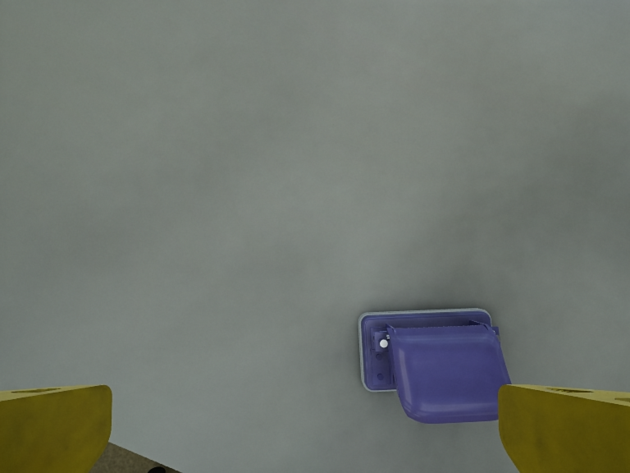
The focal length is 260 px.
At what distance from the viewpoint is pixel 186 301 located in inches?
8.21

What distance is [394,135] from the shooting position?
230mm

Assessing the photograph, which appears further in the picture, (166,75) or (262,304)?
(166,75)

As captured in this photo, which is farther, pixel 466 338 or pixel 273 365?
pixel 273 365

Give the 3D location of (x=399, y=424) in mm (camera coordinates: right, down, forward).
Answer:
(65, 145, 200)

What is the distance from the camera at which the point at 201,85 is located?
9.17 inches

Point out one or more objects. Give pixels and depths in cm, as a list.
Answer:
- purple hole punch [433,356]: 16.7 cm

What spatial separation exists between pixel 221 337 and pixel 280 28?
0.921ft

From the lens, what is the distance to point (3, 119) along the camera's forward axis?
22.5cm

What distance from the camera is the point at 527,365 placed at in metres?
0.21

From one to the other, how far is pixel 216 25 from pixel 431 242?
0.28 metres

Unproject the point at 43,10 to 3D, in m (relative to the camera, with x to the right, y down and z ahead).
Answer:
(-0.251, -0.209, 0.240)

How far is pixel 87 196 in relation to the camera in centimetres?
21.8

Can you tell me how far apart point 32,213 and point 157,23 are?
0.20m

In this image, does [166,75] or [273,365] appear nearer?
[273,365]

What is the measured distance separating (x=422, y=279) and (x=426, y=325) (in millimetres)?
36

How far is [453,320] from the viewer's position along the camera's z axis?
0.657 ft

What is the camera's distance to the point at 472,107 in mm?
235
